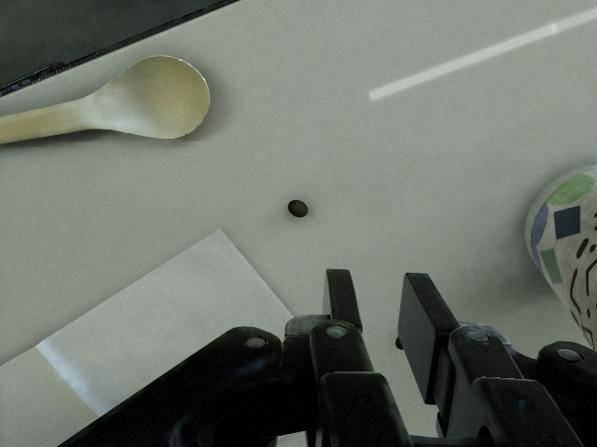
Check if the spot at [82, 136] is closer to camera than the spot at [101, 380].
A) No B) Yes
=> B
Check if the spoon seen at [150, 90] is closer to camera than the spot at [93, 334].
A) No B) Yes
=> B
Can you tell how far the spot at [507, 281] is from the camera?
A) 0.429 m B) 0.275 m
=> B
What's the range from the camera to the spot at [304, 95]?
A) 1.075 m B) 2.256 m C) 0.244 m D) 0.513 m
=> C
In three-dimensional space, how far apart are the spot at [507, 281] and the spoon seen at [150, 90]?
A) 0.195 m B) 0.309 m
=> A
